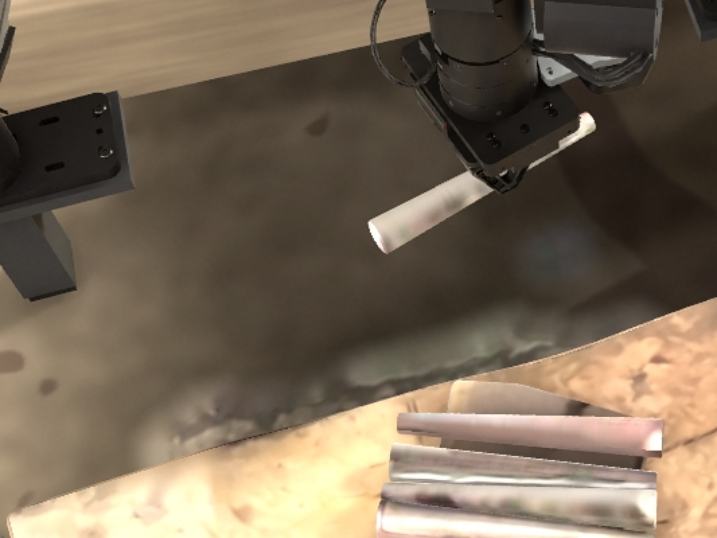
[request] Along the viewing direction, how far away is the pale pink tapered rod seen at (647, 445)? Tell me briefly.
[reply] From the lens, the pale pink tapered rod seen at (647, 445) is about 1004 millimeters away.
[request] Range to the spot at (347, 417)? Tell me briefly.
[reply] The spot at (347, 417) sits 1085 millimeters from the camera.
[request] The spot at (518, 464) — depth? Tell me briefly.
[reply] The range from the camera to the spot at (518, 464) is 1012 millimeters.
